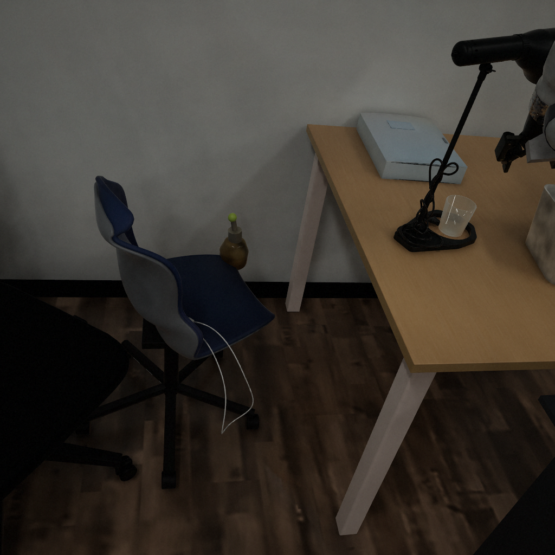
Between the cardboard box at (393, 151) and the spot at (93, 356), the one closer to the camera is the spot at (93, 356).
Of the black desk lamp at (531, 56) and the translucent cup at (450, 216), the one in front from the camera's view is the black desk lamp.
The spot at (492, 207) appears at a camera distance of 147 centimetres.
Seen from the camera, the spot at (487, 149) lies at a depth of 179 centimetres.
